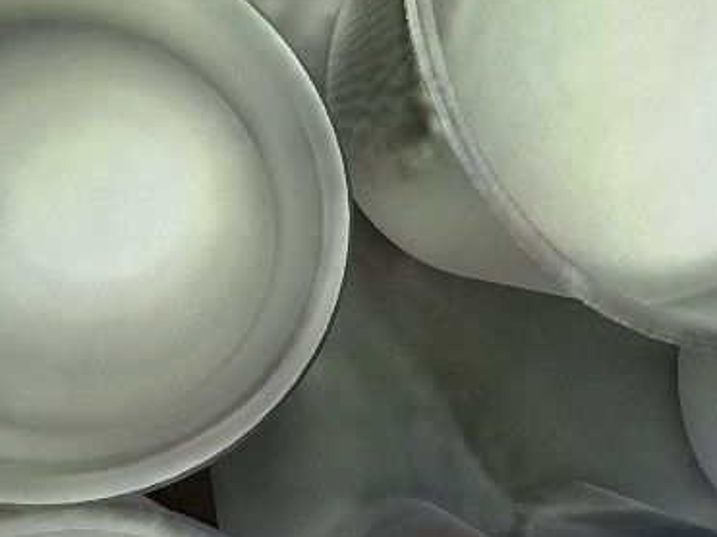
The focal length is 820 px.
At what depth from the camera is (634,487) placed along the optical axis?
0.337 m

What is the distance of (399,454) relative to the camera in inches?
12.04

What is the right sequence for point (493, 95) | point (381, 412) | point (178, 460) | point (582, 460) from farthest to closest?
point (582, 460) → point (381, 412) → point (493, 95) → point (178, 460)

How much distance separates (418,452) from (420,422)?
0.012 m

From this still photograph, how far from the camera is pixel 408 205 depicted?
242mm

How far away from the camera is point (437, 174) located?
20.3cm

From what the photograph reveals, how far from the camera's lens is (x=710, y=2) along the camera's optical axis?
23.8 centimetres

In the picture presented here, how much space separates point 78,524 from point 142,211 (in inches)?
3.19

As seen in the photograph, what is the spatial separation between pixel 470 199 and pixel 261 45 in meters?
0.060

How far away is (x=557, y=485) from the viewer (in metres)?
0.317

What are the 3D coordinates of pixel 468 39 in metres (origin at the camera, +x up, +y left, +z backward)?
(0.059, -0.029, -0.214)

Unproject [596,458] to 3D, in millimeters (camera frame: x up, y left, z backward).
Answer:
(-79, -98, -332)

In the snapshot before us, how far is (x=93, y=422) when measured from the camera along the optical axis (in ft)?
0.712

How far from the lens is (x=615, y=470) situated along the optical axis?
0.335 meters

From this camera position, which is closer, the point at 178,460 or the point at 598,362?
the point at 178,460

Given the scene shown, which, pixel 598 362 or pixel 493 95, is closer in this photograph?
pixel 493 95

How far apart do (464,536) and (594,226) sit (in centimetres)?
10.4
